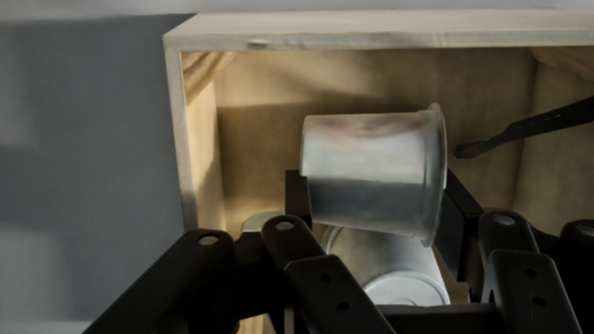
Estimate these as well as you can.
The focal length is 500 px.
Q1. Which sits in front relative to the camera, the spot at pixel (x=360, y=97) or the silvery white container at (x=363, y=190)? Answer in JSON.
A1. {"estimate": "silvery white container at (x=363, y=190)"}

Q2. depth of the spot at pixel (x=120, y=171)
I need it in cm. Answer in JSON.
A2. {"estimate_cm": 20}

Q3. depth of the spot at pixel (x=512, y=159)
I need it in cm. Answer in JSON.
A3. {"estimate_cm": 20}

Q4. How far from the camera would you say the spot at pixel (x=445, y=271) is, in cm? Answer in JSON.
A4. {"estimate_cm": 22}

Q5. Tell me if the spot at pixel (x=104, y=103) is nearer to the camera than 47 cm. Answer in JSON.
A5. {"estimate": true}

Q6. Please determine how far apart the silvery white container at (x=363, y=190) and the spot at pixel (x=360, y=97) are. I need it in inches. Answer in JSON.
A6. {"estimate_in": 2}

